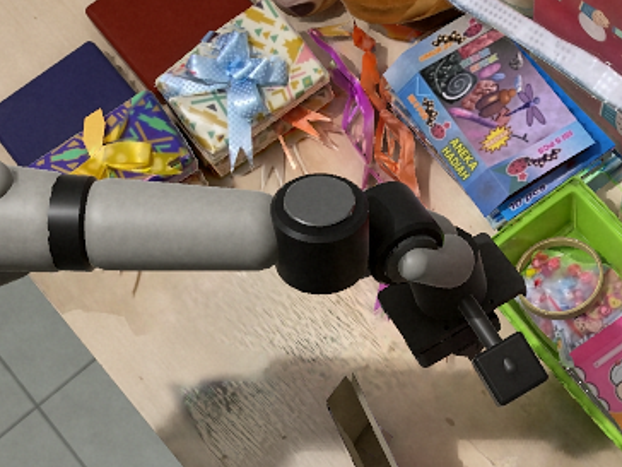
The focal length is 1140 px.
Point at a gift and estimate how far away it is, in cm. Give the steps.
Position in the image: (202, 88)
Endpoints: (191, 134), (300, 36)
Size in the image = √((300 − 191)² + (134 − 36)²) = 147 px
Actual size ≈ 15.0 cm
Depth = focal length × actual size ÷ size in the image = 1140 × 15.0 ÷ 147 = 116.3 cm
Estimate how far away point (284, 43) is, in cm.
116.8
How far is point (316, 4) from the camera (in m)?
1.24
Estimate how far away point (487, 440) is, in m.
1.11
